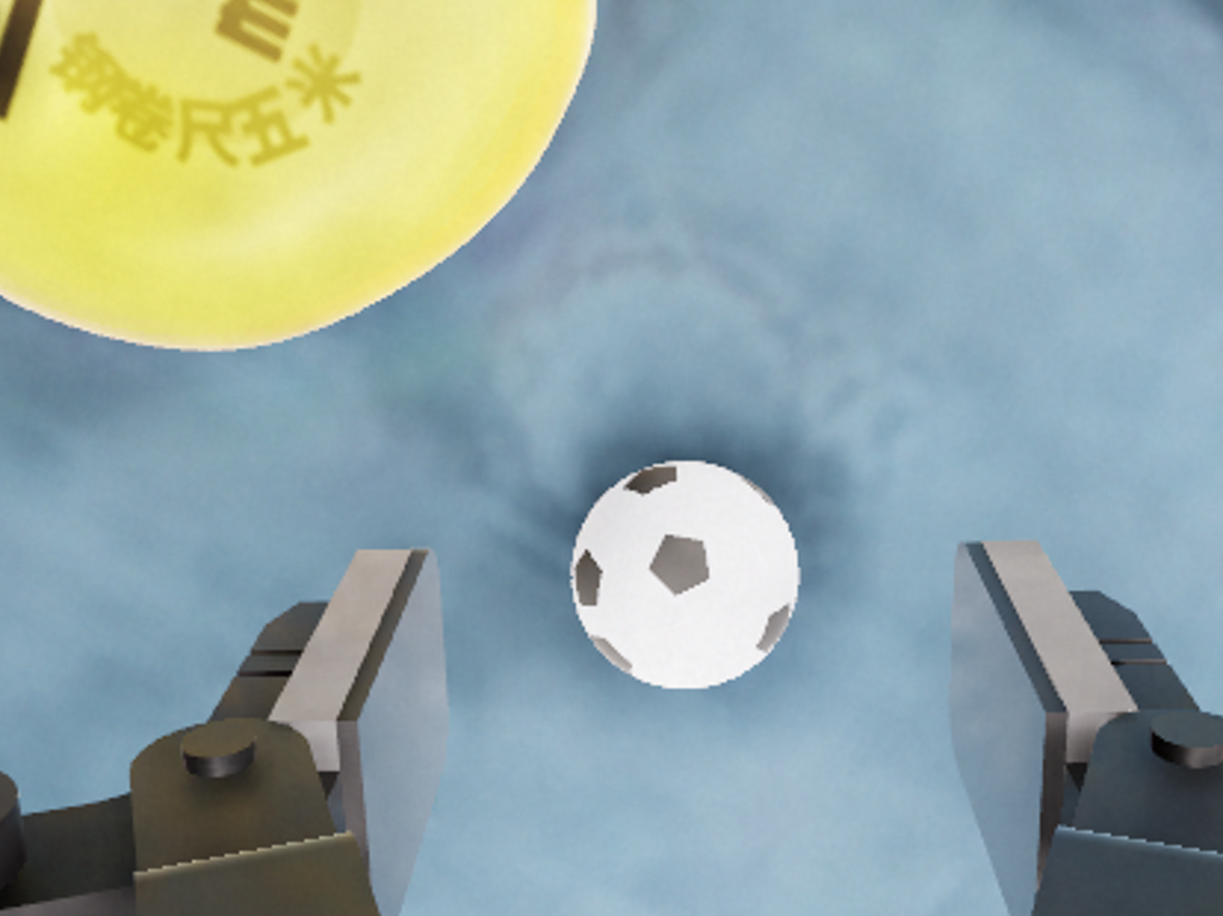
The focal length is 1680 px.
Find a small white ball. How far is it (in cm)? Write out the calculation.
Position in the image: (654, 586)
Edges: (685, 461), (685, 687)
Span in pixels = 687 - 461 = 226 px
Real span ≈ 2.2 cm
Distance = focal length · real span / span in pixels = 1680 · 2.2 / 226 = 16.4 cm
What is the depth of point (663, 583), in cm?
16.1
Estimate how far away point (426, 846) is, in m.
0.196
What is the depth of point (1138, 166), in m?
0.170
